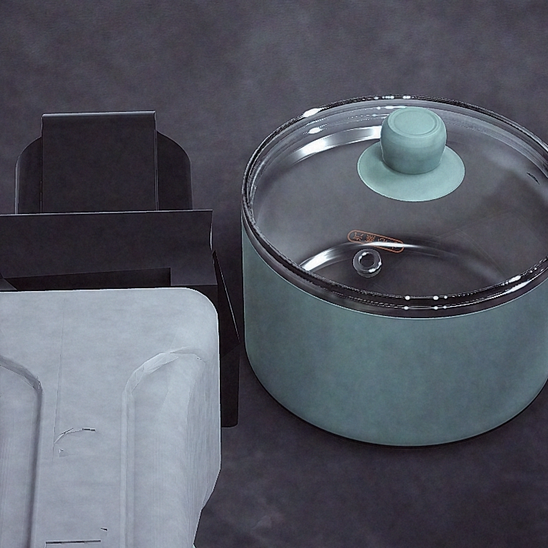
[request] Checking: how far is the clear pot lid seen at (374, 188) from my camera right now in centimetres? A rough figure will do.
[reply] 98 cm, roughly.
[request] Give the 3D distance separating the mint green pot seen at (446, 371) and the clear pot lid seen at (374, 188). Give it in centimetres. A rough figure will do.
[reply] Somewhere around 9 cm.
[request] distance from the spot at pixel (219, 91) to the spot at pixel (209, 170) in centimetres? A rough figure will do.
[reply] Just about 7 cm.
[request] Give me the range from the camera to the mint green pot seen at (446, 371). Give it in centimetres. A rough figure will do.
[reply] Depth: 97 cm.
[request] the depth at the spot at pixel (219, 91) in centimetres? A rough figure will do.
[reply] 122 cm or so.
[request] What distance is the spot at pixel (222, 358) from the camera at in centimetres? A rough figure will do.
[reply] The spot at pixel (222, 358) sits about 58 cm away.
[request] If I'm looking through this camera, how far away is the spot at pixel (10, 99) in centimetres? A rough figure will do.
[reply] Somewhere near 121 cm.
